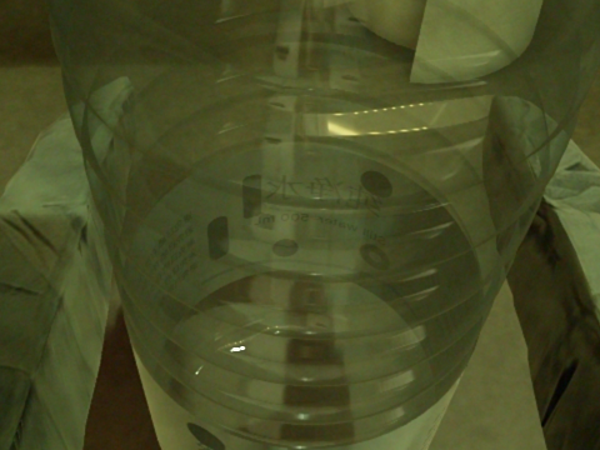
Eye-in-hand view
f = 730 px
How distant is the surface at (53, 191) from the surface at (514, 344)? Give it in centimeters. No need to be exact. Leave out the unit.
19
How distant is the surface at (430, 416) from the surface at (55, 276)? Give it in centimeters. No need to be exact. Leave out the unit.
7
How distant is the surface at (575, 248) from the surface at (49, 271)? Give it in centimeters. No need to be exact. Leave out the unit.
6
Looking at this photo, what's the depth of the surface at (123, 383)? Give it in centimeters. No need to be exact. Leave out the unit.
23
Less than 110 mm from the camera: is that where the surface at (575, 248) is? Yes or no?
yes
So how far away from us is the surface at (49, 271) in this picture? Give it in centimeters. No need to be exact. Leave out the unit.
8
